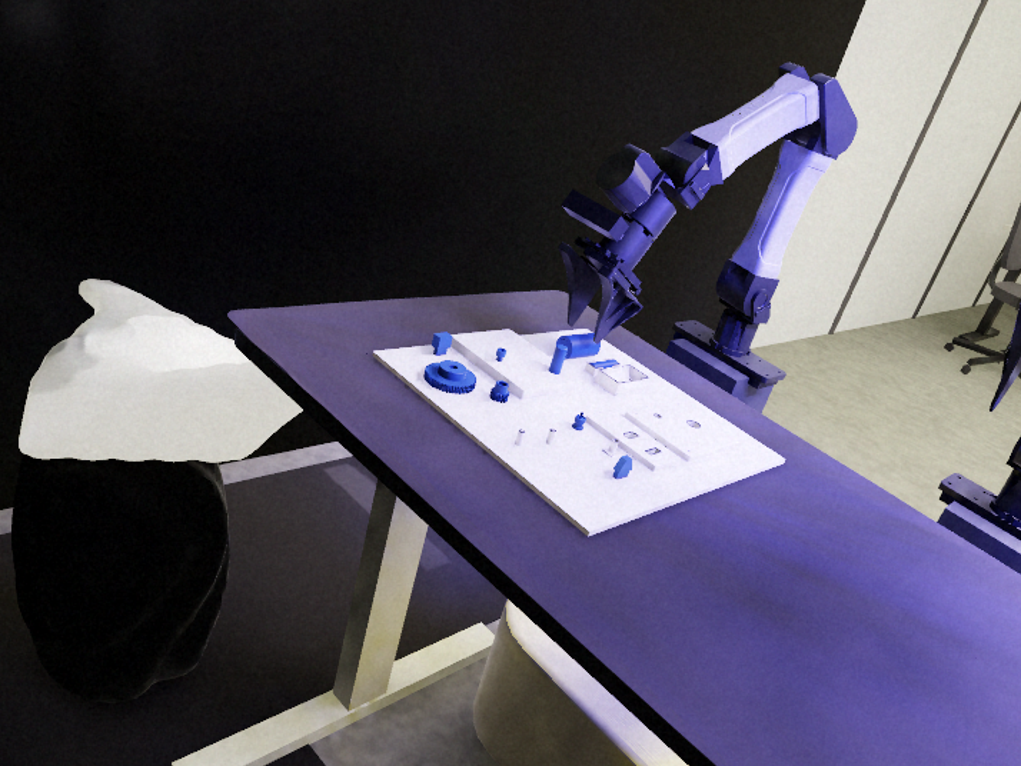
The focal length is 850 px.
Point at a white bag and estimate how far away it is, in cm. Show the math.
Pixel: (178, 389)
Opposite edges: (46, 355), (246, 455)
Size in the image = √((246 − 46)² + (455 − 355)²) = 224 px
Real size ≈ 31.3 cm
Distance = focal length × real size ÷ size in the image = 850 × 31.3 ÷ 224 = 118.8 cm
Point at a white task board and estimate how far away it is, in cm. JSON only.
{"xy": [534, 412], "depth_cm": 101.3}
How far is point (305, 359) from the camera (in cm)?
97.0
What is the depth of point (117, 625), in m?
1.255
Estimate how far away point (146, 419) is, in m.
1.112
